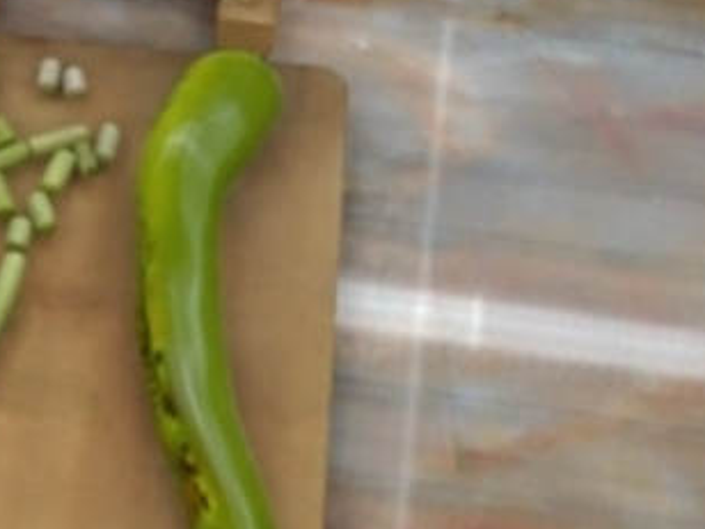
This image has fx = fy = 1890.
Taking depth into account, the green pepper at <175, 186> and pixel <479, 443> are 133mm apart.
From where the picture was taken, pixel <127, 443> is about 595mm away.
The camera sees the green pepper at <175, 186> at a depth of 631mm.
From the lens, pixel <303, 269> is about 659mm away.
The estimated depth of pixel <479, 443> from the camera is 637mm.
